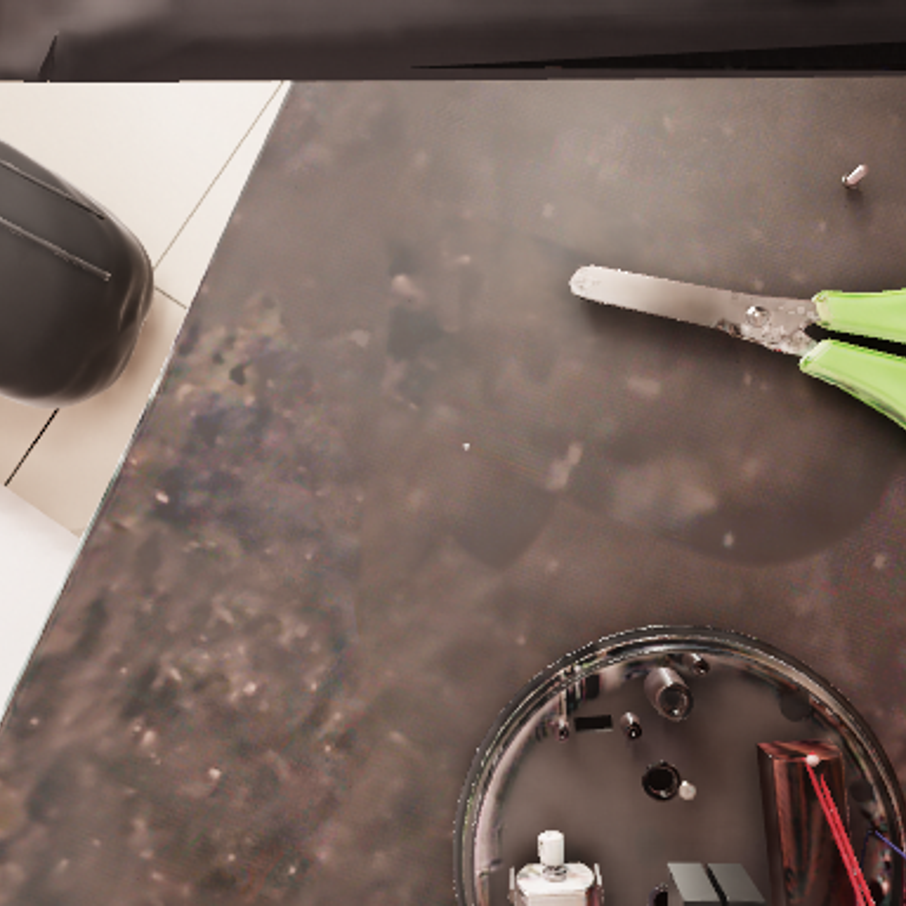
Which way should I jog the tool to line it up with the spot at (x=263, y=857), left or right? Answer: left
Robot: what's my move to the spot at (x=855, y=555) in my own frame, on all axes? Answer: 0.047 meters right; 0.080 meters up; 0.016 meters forward
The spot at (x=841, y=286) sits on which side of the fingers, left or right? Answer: right
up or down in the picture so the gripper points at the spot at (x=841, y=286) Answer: up
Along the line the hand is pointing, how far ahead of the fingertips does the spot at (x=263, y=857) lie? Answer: 0.019 meters
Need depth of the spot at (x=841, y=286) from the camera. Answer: 0.212 meters
